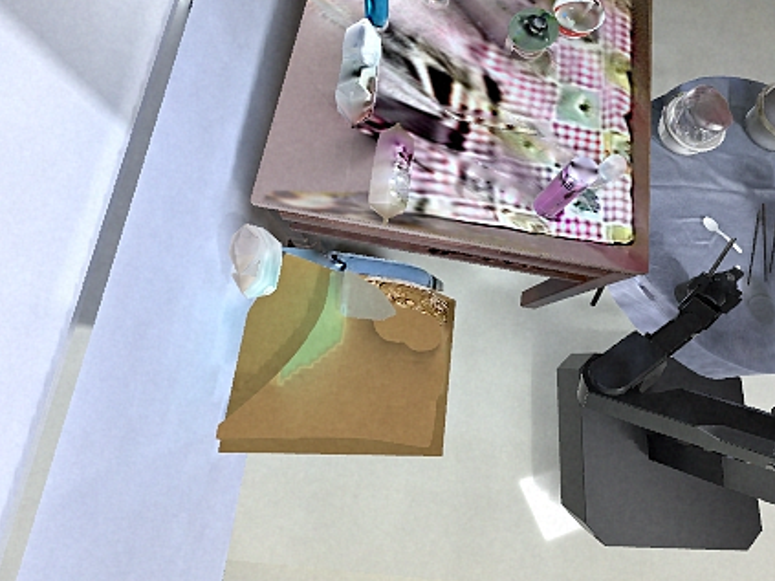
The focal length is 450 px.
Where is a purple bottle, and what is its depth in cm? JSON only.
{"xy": [567, 187], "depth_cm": 93.3}
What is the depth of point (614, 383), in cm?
89.2
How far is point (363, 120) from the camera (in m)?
1.122
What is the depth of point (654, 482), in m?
1.502
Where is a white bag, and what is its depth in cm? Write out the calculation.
Pixel: (358, 88)
Endpoints: (351, 124), (367, 18)
Span in the image = √((367 - 351)² + (124 - 18)²) = 107 px
True span ≈ 26.6 cm
Depth = focal length × true span / span in the image = 450 × 26.6 / 107 = 111.9 cm
